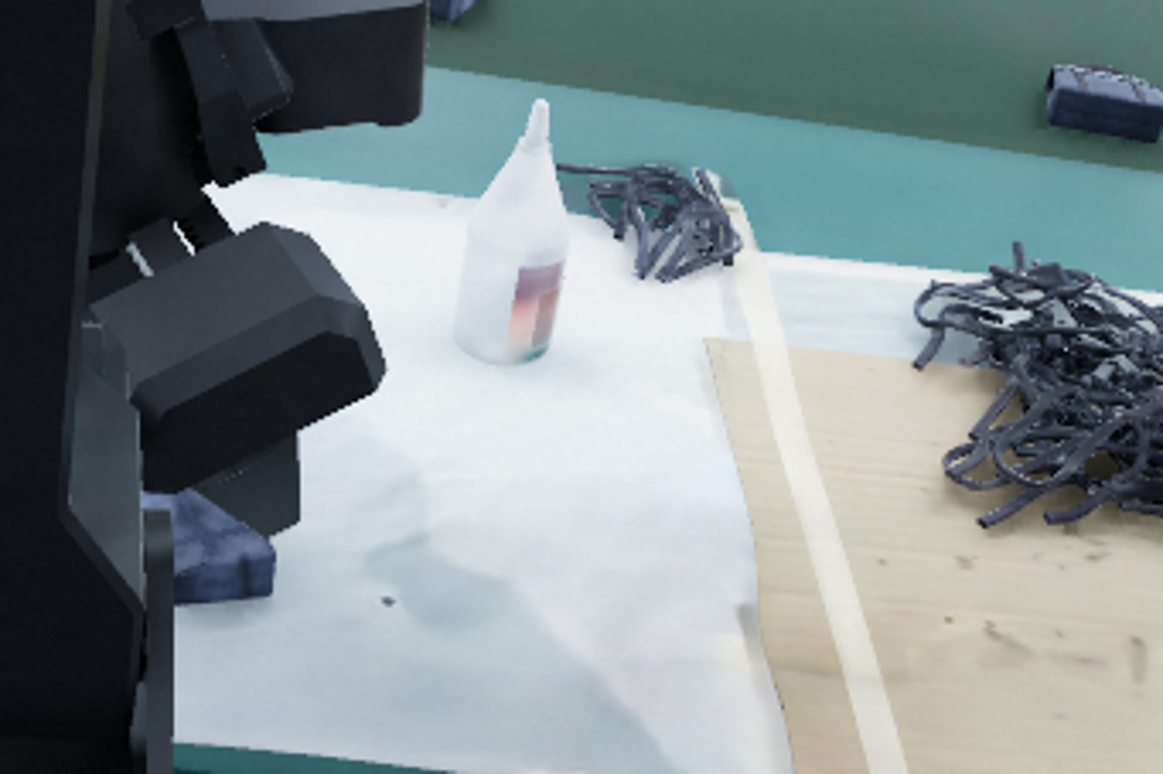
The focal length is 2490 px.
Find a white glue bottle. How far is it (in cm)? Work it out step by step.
Pixel: (496, 294)
Endpoints: (497, 364), (533, 146)
Span in the image = sqrt((533 - 497)^2 + (364 - 146)^2) = 221 px
Actual span ≈ 7.0 cm
Distance = focal length * actual span / span in the image = 2490 * 7.0 / 221 = 78.9 cm
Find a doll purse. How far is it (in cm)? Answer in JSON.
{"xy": [1120, 97], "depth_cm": 97.5}
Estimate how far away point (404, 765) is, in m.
0.634
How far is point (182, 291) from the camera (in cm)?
55.0
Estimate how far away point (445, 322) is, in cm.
79.8
